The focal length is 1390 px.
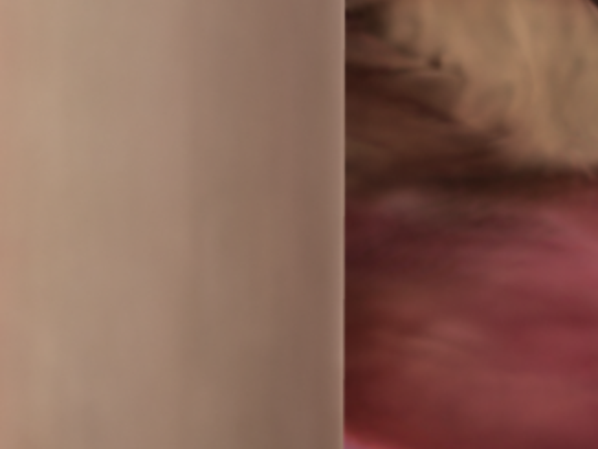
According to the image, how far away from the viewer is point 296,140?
0.097 metres

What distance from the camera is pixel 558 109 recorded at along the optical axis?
14.4 cm

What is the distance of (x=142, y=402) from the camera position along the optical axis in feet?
0.287

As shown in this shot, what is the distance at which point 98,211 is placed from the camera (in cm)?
8.8

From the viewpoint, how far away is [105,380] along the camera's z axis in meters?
0.087

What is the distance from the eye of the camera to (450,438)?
13.5cm

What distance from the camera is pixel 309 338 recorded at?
0.097m

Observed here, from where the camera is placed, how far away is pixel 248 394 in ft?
0.300

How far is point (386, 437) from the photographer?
137 millimetres
